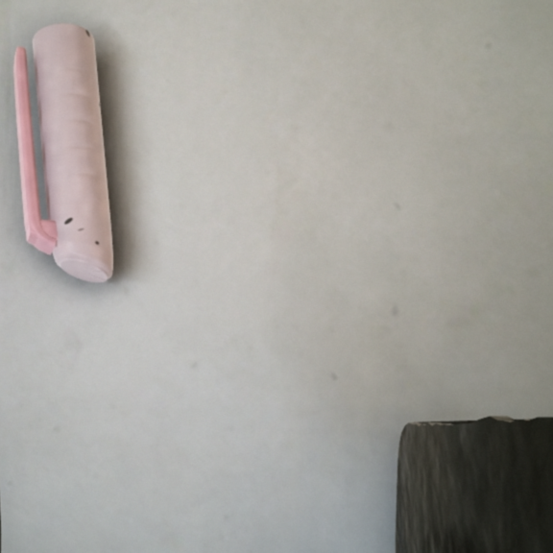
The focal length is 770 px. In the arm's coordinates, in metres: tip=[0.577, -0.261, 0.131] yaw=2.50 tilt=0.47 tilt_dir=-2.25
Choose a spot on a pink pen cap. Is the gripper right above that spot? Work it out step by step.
Pink pen cap: at (74, 82)
Where the gripper would land: (207, 501)
Gap right in the picture ≈ -0.028 m
Gap up in the picture ≈ 0.085 m
Picture right, in the arm's axes = (cos(yaw), sin(yaw)) = (cos(2.50), sin(2.50)) = (-0.801, 0.598)
Picture up, in the arm's axes = (-sin(yaw), cos(yaw)) = (-0.598, -0.801)
Move = gap right · picture right + gap up · picture up = -0.028 · (-0.801, 0.598) + 0.085 · (-0.598, -0.801) = (-0.028, -0.085) m
New position = tip + move = (0.577, -0.261) + (-0.028, -0.085) = (0.549, -0.346) m
Distance to move = √((-0.028)² + (-0.085)²) = 0.089 m
Lined up (within 0.02 m)? 0.089 ≥ 0.02, so no
